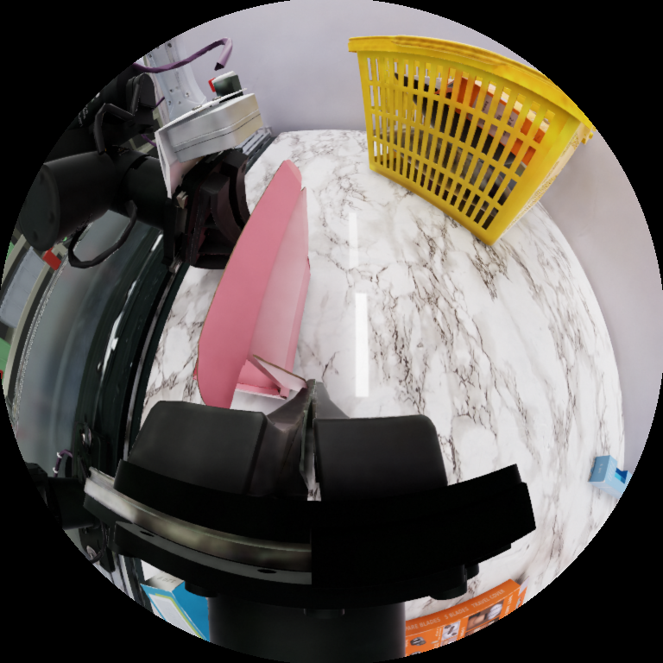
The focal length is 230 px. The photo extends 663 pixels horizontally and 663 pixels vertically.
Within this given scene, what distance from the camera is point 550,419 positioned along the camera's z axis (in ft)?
0.521

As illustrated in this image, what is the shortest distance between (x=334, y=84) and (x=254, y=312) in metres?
0.694

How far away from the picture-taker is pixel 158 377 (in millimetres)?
191

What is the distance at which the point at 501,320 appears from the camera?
0.209 m

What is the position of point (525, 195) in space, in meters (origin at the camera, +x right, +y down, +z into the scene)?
(0.213, -0.149, 0.157)

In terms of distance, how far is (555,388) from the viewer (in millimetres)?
172

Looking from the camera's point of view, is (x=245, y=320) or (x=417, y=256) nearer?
(x=245, y=320)

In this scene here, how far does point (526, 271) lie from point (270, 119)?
0.729 metres

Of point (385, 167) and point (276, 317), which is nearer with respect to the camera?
point (276, 317)

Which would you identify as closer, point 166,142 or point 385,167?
point 166,142

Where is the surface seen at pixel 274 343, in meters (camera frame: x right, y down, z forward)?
(-0.033, 0.007, 0.130)

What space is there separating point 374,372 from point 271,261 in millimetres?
128

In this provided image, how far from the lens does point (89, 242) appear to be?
12.91 inches

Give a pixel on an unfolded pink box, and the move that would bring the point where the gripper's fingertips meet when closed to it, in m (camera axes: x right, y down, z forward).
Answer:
(274, 272), offset (-0.020, -0.055, -0.025)

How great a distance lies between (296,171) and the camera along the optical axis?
0.133 m

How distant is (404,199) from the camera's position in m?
0.296

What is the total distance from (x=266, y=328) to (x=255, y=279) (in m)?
0.027

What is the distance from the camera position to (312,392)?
0.114 m

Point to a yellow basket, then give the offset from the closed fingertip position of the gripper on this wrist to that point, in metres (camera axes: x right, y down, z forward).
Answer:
(539, 183), offset (0.229, -0.181, -0.003)
